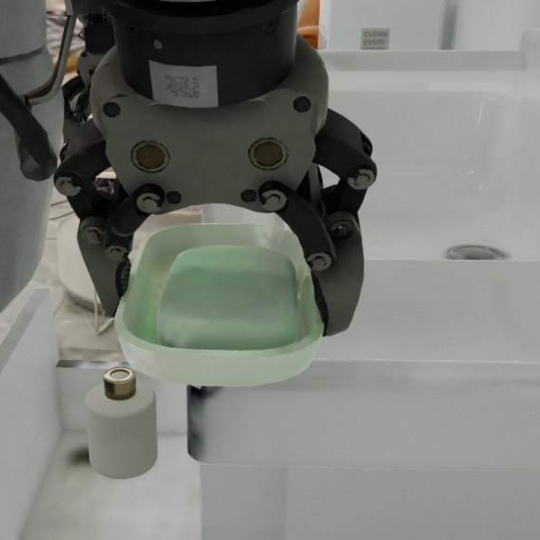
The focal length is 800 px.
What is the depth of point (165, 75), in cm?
23.5
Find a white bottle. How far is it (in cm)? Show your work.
Pixel: (124, 428)
Opposite edges: (120, 400), (125, 479)
Apparent span = √((125 − 120)² + (479 − 400)²) = 79 px
Actual span ≈ 7.7 cm
Distance = focal length × actual span ÷ apparent span = 800 × 7.7 ÷ 79 = 78.0 cm
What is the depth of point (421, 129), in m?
1.110
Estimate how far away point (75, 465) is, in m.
0.772
